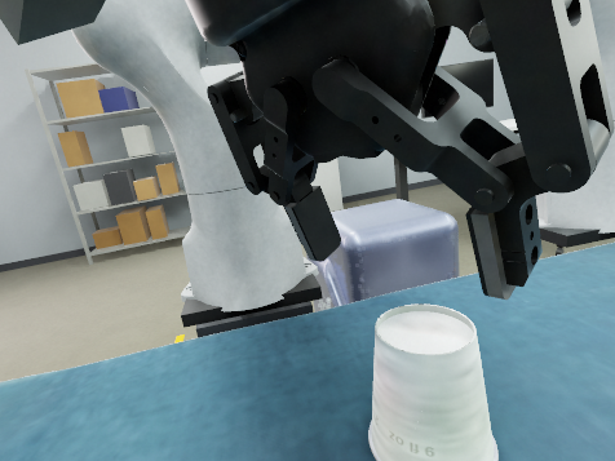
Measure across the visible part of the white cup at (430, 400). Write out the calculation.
Actual size ~ 6.4 cm
Edges: (372, 411), (485, 391)
Size in the image = sqrt((485 - 372)**2 + (411 - 391)**2) = 115 px
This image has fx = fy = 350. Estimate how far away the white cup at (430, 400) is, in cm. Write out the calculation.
Depth = focal length * actual size / size in the image = 350 * 6.4 / 115 = 19.5 cm
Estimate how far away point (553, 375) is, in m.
0.258
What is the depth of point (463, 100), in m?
0.113
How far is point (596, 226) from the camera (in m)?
0.465
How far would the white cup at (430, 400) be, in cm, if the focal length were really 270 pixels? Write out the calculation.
Depth = focal length * actual size / size in the image = 270 * 6.4 / 115 = 15.0 cm
